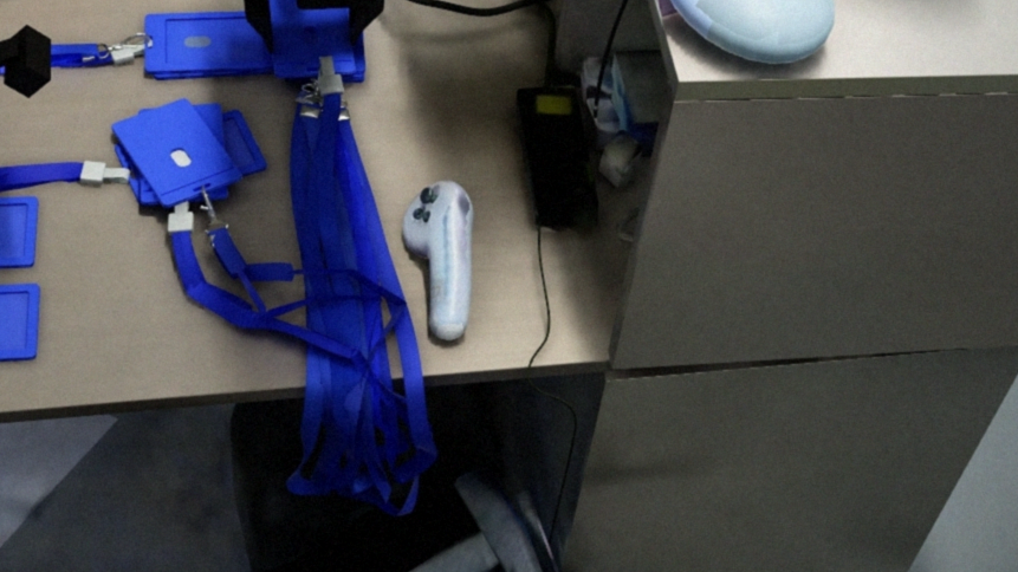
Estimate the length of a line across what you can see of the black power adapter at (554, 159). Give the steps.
True size ≈ 5.3 cm
Edges: (525, 165), (588, 153)
Size in pixels = √((588 - 525)² + (165 - 153)²) = 64 px
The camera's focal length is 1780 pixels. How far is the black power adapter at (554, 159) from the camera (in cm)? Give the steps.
Depth = focal length · true size / size in pixels = 1780 · 5.3 / 64 = 147.4 cm
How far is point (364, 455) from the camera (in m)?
1.387
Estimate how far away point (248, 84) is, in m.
1.527
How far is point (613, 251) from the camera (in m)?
1.441
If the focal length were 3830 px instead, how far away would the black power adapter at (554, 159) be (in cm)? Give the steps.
Depth = focal length · true size / size in pixels = 3830 · 5.3 / 64 = 317.2 cm
